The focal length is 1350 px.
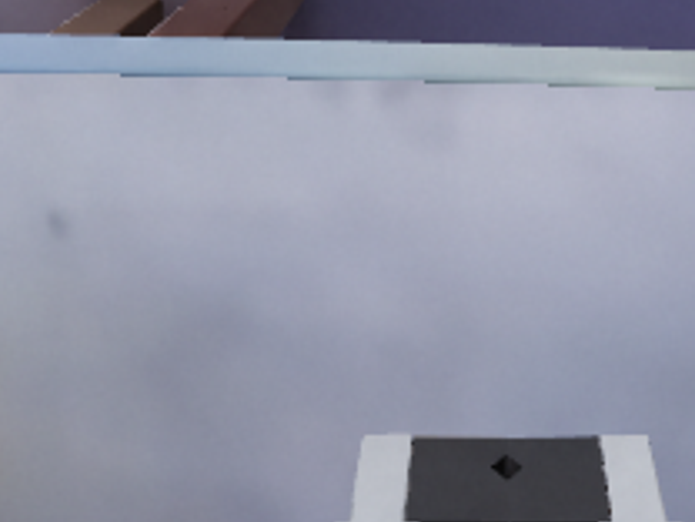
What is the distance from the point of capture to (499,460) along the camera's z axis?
133 millimetres

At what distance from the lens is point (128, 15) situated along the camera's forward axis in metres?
0.936

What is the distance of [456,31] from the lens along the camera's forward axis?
97.8 centimetres

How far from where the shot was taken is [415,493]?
0.128 m

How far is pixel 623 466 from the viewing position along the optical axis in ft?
0.427

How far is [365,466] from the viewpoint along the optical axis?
0.133 meters
